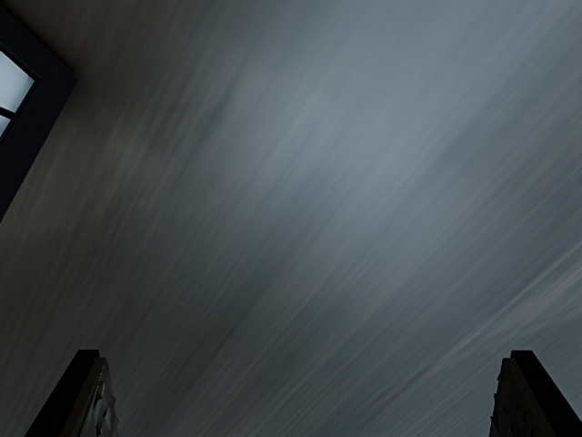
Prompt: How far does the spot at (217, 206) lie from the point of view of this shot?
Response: 13 inches.

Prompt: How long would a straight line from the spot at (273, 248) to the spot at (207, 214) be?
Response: 2 inches.

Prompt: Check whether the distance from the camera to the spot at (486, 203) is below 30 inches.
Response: Yes.

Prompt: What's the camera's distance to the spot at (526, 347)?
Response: 18 inches.

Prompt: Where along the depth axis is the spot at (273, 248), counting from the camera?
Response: 14 inches.

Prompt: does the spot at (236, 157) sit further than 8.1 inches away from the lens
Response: Yes.

